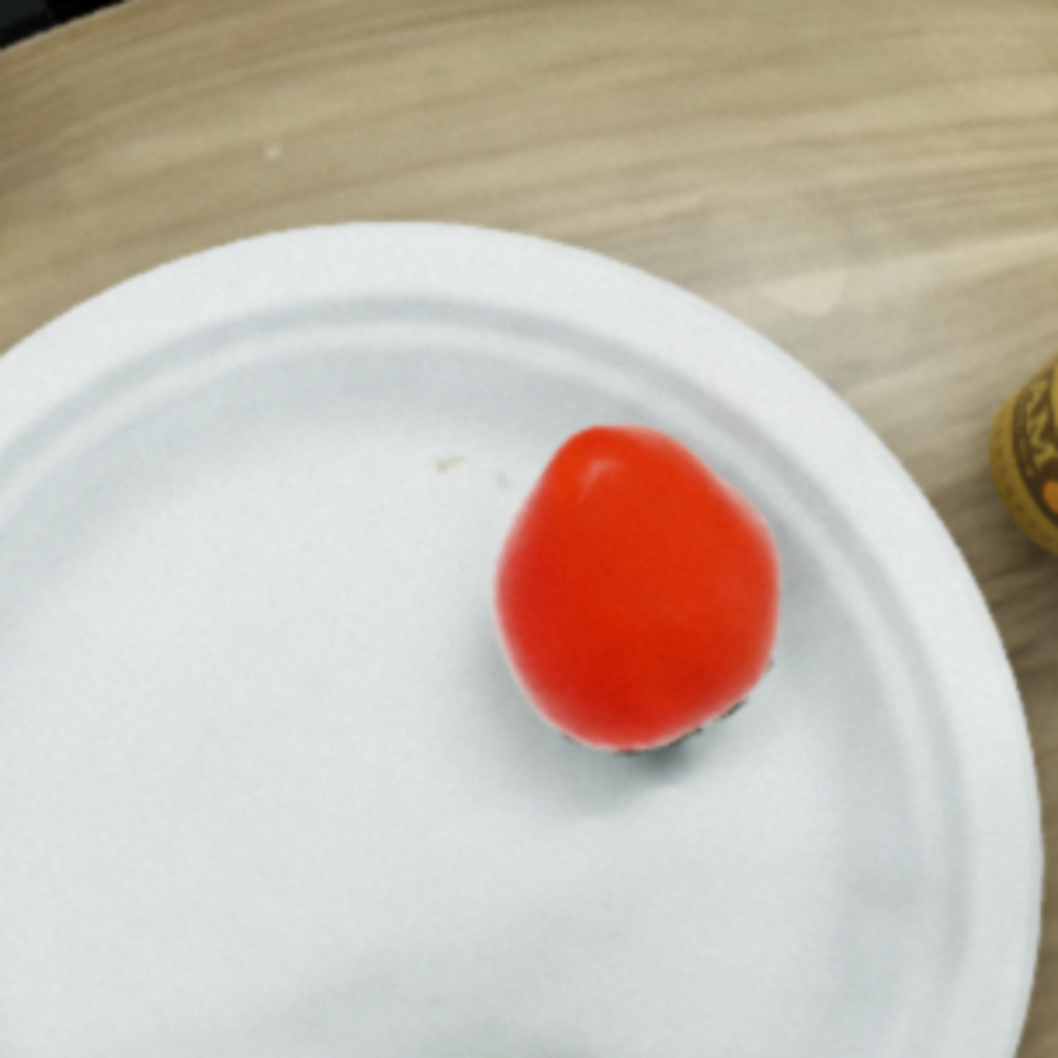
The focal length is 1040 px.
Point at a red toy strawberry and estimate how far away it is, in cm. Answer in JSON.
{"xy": [643, 636], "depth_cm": 13.3}
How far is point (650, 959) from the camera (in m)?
0.168
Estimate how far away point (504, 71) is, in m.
0.193
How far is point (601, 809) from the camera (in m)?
0.171
